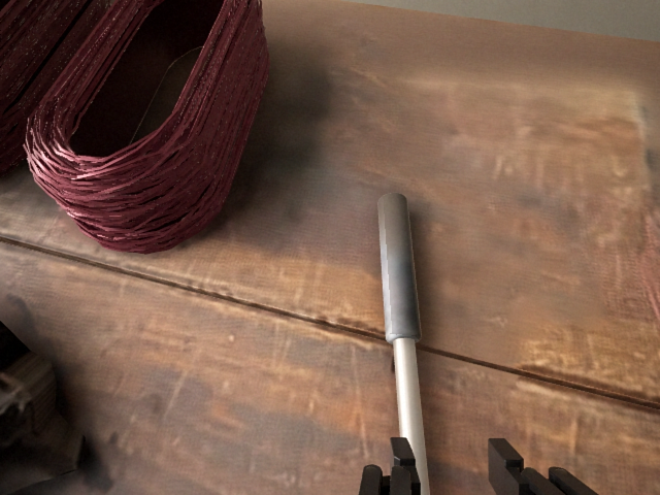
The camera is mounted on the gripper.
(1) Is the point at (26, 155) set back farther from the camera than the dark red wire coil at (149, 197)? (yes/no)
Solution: Yes
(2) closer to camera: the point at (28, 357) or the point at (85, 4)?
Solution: The point at (28, 357)
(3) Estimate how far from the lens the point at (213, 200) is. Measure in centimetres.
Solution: 32.9 centimetres
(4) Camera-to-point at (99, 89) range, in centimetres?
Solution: 32.6 centimetres
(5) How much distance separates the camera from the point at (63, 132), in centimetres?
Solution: 28.6 centimetres
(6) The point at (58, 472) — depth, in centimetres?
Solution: 23.4 centimetres
